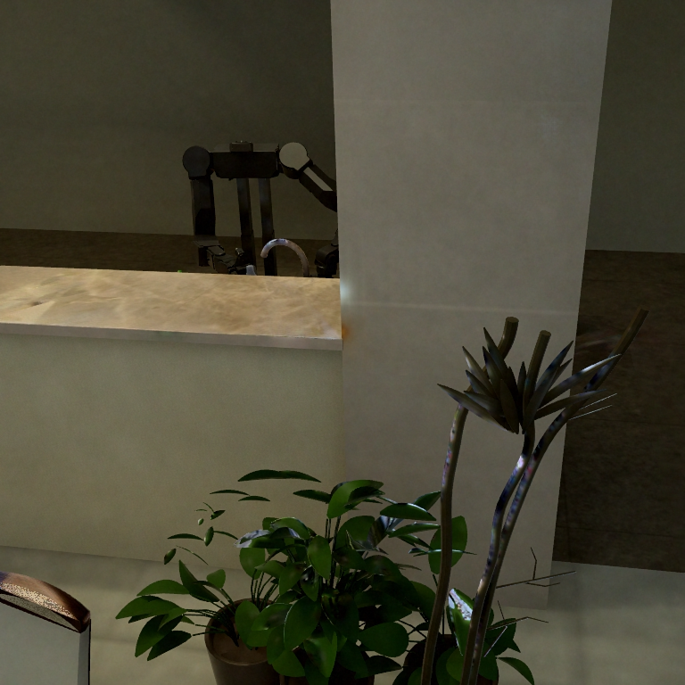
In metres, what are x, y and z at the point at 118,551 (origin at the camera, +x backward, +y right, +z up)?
(-3.395, -0.863, -0.804)

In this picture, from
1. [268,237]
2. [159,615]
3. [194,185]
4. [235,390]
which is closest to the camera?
[159,615]

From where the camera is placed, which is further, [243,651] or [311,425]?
[311,425]

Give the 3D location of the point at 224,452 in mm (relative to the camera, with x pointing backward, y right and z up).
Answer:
(-3077, -412, -384)

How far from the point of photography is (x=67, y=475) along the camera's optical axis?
3.254m

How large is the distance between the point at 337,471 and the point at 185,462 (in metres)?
0.546

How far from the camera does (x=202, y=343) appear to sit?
2877 mm

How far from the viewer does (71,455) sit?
3.202 meters

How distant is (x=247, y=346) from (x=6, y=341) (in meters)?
0.851

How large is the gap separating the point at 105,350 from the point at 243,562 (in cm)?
85.8

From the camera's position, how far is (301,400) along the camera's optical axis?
9.575ft

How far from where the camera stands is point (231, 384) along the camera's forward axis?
2935mm

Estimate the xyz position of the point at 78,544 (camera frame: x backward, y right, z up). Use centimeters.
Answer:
(-341.4, -102.3, -78.1)

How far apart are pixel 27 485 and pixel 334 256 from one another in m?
1.440

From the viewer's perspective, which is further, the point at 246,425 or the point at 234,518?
the point at 234,518

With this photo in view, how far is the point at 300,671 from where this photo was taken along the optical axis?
87.84 inches

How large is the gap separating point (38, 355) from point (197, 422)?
0.586m

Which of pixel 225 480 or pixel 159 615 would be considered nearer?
pixel 159 615

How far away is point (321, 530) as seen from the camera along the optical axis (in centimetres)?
316.9

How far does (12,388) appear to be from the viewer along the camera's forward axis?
3.101 meters

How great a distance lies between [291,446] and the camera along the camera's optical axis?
9.890ft

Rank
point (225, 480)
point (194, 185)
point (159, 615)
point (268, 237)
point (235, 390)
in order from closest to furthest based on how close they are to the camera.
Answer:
point (159, 615) → point (235, 390) → point (225, 480) → point (194, 185) → point (268, 237)

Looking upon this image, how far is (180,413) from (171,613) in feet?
2.675
